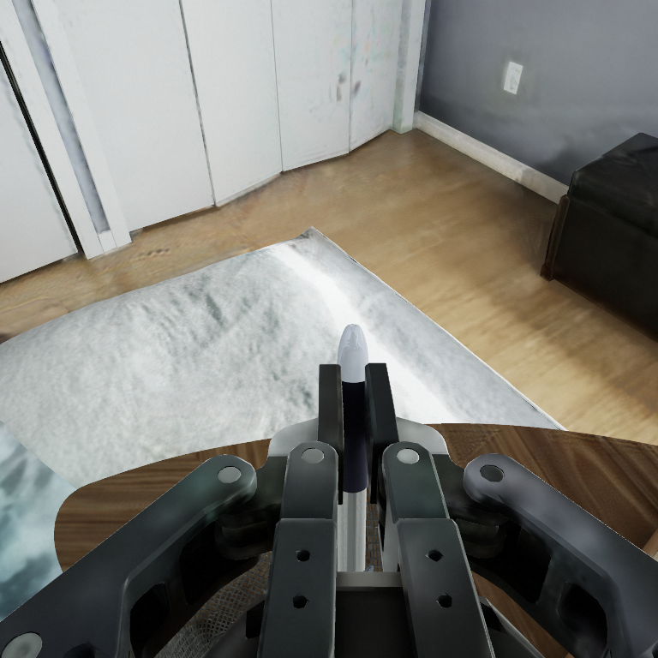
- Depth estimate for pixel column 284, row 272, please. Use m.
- About 1.257m
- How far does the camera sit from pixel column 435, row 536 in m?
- About 0.100m
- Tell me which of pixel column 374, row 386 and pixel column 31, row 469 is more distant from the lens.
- Pixel column 31, row 469
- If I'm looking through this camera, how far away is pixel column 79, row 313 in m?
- About 1.160m
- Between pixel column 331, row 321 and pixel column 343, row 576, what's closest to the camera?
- Pixel column 343, row 576
